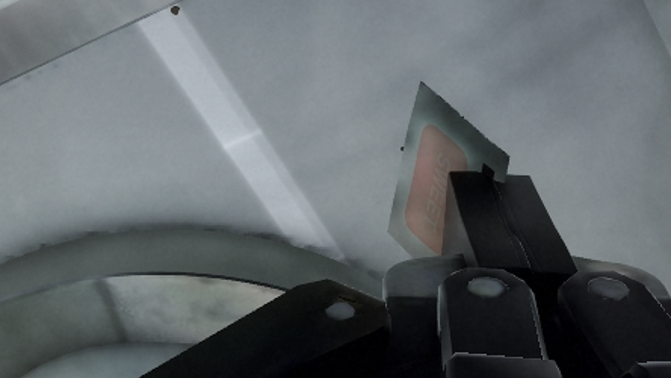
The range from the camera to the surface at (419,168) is 7.0 inches.
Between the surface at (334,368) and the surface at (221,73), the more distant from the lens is the surface at (221,73).
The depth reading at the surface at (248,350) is 4.4 inches.
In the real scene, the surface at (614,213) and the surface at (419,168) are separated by 3.4 inches, point to point.
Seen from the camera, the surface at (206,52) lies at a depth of 8.4 inches.
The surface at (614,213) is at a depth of 9.7 inches.
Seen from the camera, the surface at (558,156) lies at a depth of 9.2 inches.
